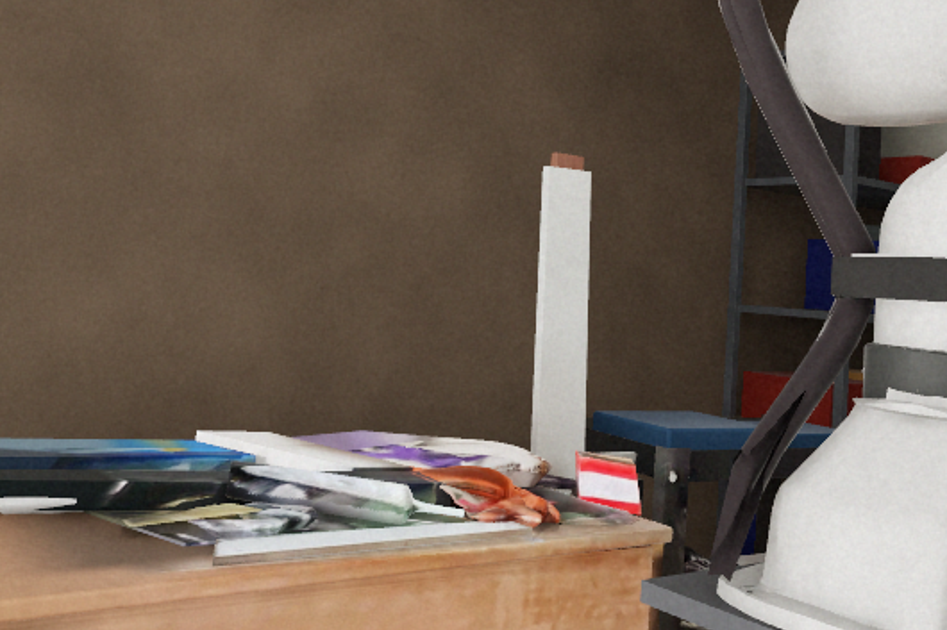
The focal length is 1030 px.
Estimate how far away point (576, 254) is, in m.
1.764
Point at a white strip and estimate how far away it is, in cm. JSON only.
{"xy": [465, 532], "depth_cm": 112.0}
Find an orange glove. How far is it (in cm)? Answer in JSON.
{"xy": [533, 507], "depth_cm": 120.6}
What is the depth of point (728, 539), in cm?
54.7
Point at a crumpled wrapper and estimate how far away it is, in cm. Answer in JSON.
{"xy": [284, 520], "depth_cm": 107.7}
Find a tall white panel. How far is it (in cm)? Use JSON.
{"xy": [561, 311], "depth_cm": 174.7}
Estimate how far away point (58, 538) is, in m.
1.015
